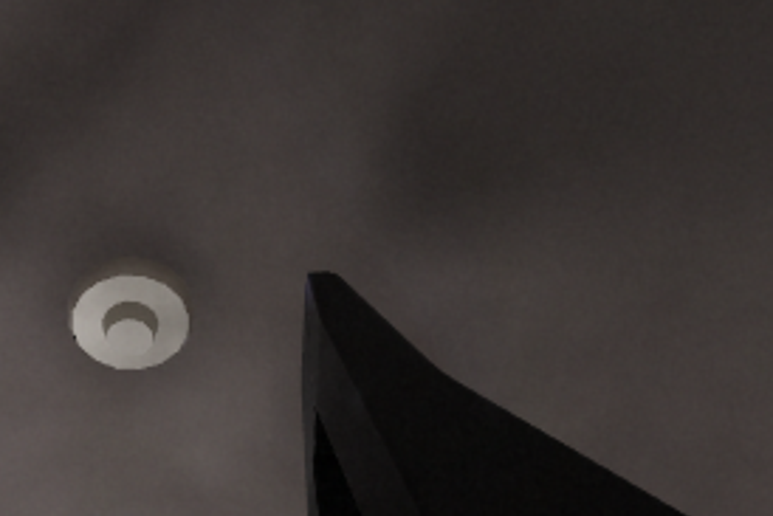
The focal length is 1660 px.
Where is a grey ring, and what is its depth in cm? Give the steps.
Position in the image: (148, 325)
Edges: (68, 312), (193, 312)
Size in the image = 193 - 68 = 125 px
Physical size ~ 1.3 cm
Depth = focal length * physical size / size in the image = 1660 * 1.3 / 125 = 17.3 cm
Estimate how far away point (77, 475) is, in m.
0.19
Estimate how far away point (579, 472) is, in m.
0.11
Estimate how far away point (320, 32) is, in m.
0.16
